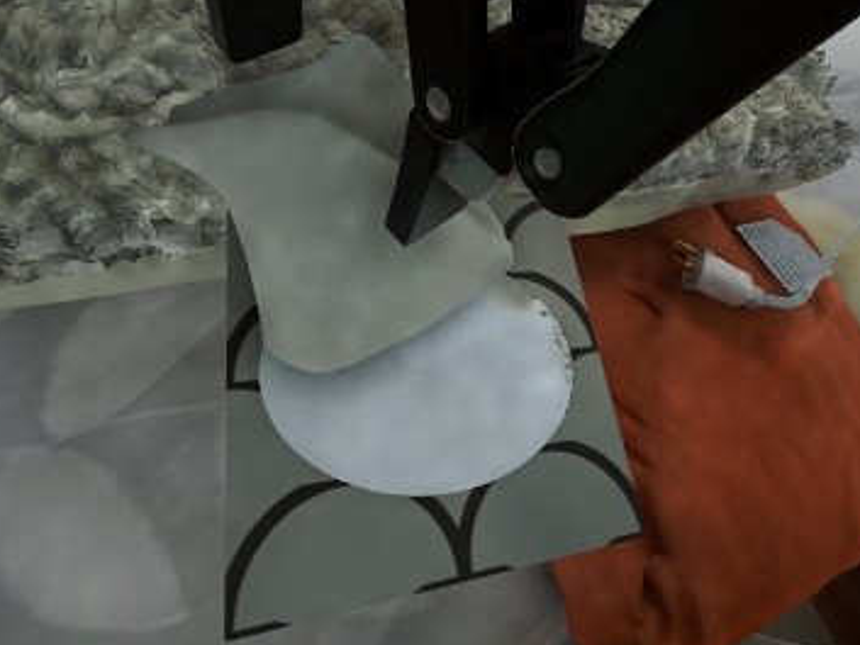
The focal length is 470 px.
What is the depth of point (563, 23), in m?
0.069
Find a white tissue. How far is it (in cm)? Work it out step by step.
Pixel: (310, 164)
Opposite edges: (246, 82), (413, 335)
Span in the image = √((413 - 246)² + (335 - 82)²) = 303 px
True span ≈ 7.9 cm
Depth = focal length · true span / span in the image = 470 · 7.9 / 303 = 12.3 cm
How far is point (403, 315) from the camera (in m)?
0.128
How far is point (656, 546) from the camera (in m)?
0.243
